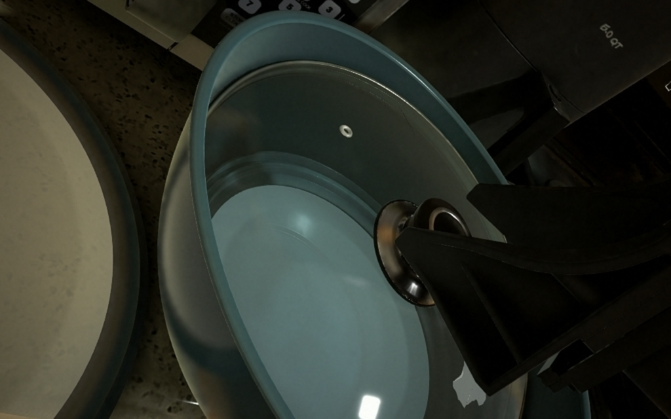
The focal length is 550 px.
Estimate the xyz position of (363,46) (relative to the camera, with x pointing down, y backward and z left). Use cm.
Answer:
(-10.4, -35.2, -1.8)

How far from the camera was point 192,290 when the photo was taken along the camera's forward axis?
19.8 centimetres

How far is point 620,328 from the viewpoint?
187mm

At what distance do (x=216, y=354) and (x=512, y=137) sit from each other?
1.294 feet

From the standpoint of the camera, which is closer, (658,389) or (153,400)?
(658,389)

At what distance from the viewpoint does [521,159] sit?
1.726 ft

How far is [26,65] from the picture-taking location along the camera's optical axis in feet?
0.967

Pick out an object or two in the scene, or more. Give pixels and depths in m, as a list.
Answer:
- blue bowl [221,368]: 0.193 m

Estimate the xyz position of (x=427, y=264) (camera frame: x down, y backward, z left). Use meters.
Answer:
(0.025, -0.255, -0.042)

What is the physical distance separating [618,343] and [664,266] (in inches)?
2.11

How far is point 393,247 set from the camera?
28.5 centimetres

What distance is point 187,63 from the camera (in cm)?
41.3

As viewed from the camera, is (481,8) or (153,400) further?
(481,8)

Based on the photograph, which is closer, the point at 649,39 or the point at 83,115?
the point at 83,115

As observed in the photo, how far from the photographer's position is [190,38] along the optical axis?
354mm

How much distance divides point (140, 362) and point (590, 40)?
0.449m

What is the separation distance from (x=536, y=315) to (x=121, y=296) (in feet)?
0.635

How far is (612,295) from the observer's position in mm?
196
